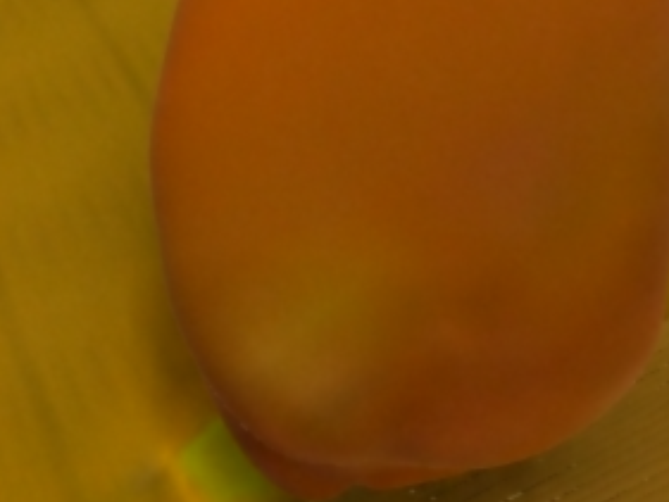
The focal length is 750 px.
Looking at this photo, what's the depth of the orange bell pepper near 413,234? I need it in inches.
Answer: around 3.1 inches
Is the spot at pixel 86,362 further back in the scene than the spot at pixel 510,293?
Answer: yes
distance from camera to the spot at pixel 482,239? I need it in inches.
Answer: around 3.1 inches
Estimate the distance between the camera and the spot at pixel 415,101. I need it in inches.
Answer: around 3.3 inches
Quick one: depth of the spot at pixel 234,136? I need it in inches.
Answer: around 3.2 inches
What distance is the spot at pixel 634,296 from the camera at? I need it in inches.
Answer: around 3.2 inches
